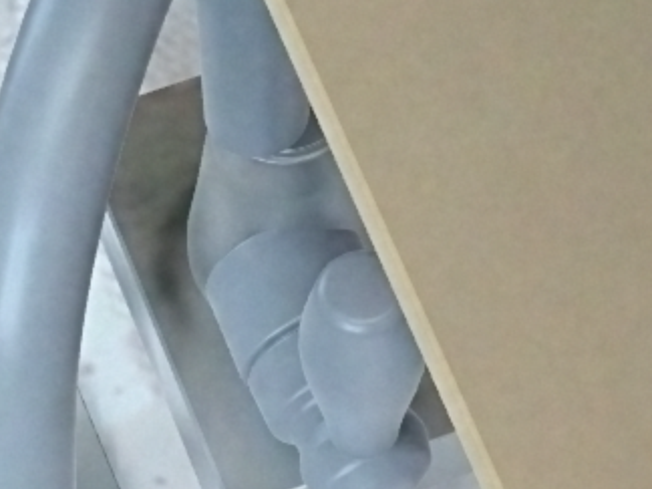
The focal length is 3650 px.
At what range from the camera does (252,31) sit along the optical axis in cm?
60.5

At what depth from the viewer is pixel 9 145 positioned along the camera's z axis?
501mm

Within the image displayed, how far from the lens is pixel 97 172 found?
50.3 centimetres

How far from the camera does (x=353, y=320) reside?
598mm

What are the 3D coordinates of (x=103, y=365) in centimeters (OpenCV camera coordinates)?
(-4.3, 2.3, 70.8)

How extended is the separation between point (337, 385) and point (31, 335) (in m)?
0.113

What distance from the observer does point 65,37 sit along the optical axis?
50.1 centimetres

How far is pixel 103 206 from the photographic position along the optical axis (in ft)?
1.663

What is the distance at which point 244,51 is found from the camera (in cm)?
61.1

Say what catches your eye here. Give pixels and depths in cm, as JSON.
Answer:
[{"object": "tap spout", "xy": [3, 331], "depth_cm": 50.6}]

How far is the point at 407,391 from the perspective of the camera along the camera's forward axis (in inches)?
24.31

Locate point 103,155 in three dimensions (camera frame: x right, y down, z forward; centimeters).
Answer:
(-3.1, -1.2, 50.3)
